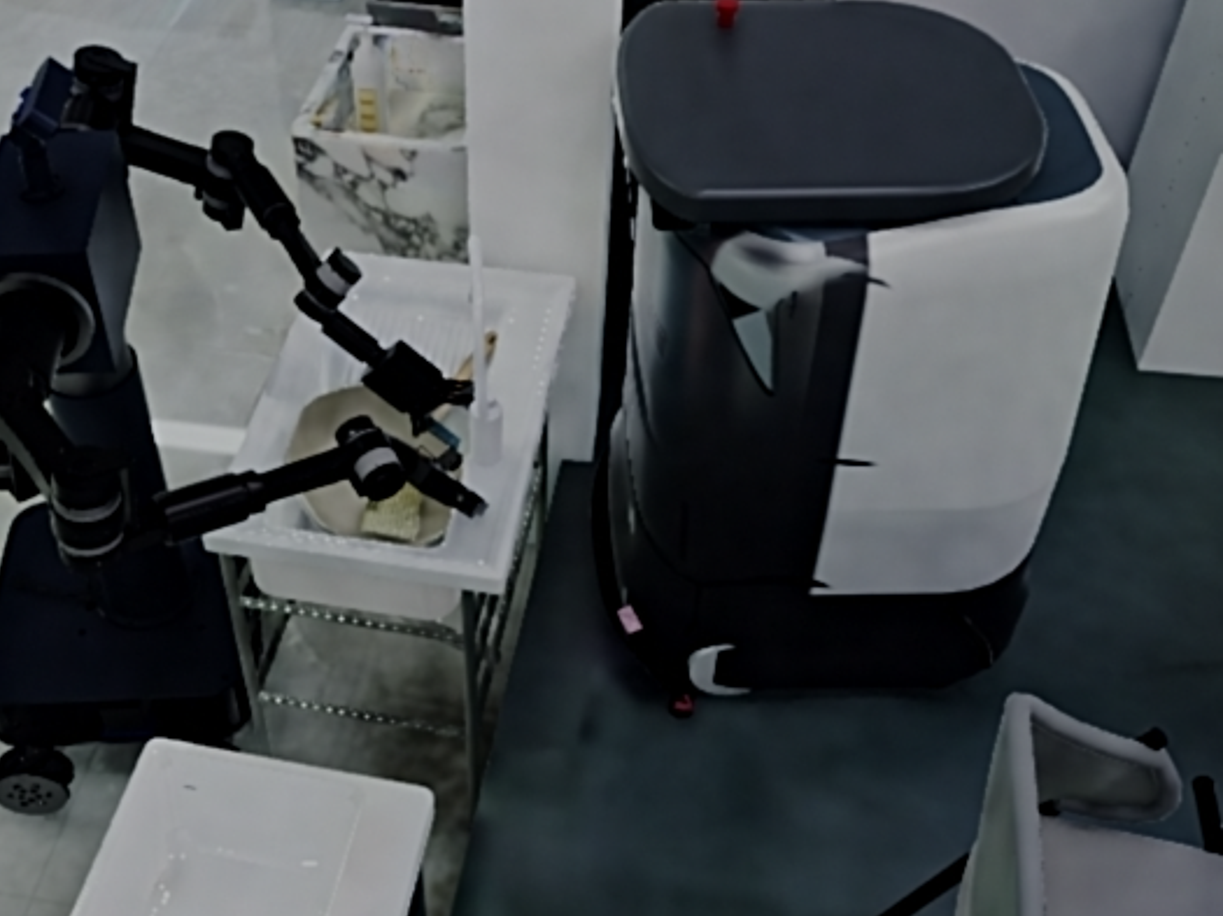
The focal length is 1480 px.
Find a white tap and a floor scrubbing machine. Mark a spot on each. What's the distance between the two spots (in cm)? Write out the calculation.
White tap: pixel (490, 416), depth ≈ 229.0 cm
Floor scrubbing machine: pixel (809, 446), depth ≈ 218.2 cm
Offset in the image plane ≈ 47.1 cm
Depth offset = 229.0 − 218.2 = 10.8 cm
Straight-line distance = √(offset in the image plane² + depth offset²) = √(47.1² + 10.8²) = 48.3 cm
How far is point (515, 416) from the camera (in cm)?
243.5
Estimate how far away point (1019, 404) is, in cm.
218.0
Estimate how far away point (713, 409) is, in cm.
218.3
